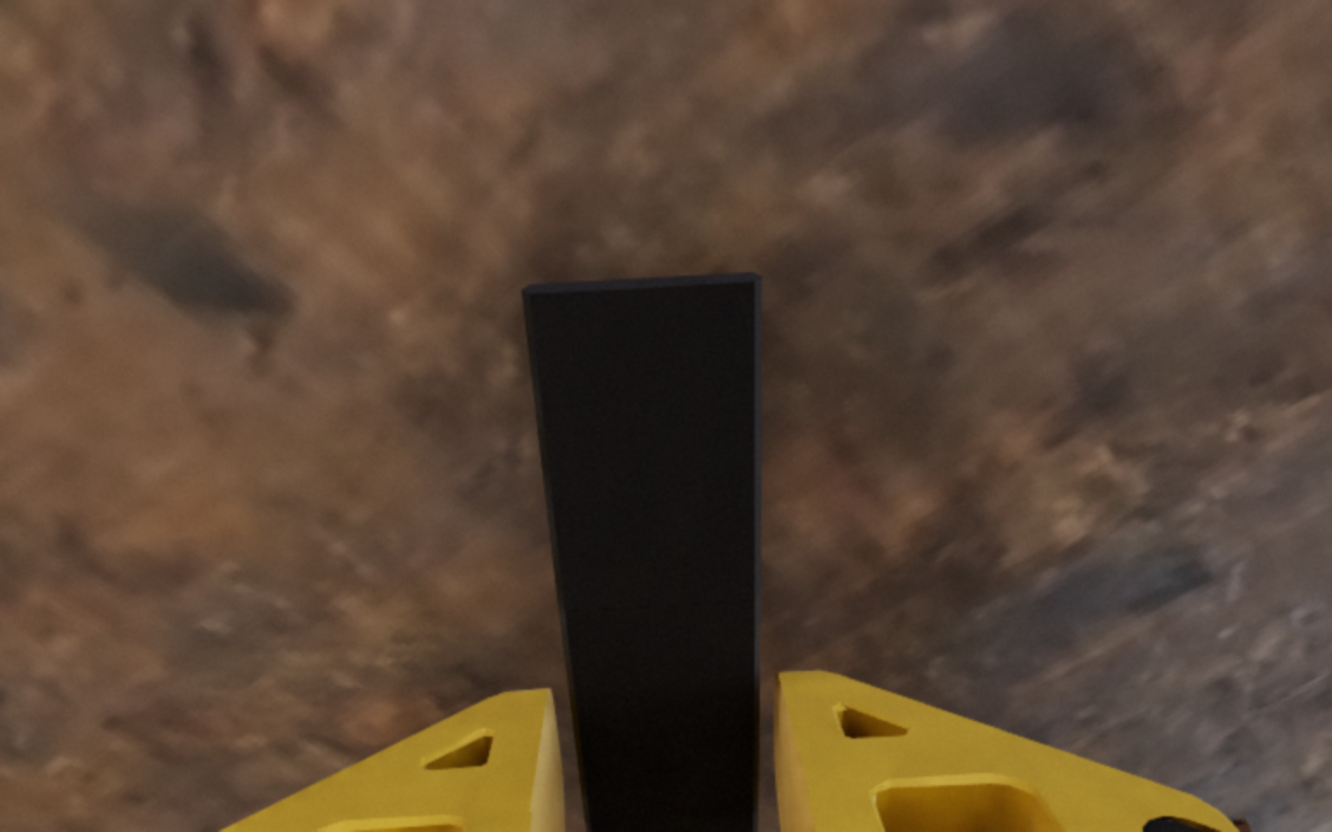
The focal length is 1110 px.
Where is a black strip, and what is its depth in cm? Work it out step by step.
Location: (633, 597)
Endpoints: (551, 552), (761, 552)
Apparent span = 761 − 551 = 210 px
Real span ≈ 1.6 cm
Distance = focal length × real span ÷ apparent span = 1110 × 1.6 ÷ 210 = 8.5 cm
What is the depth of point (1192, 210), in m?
0.10
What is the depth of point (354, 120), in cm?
8.6
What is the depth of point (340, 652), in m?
0.12
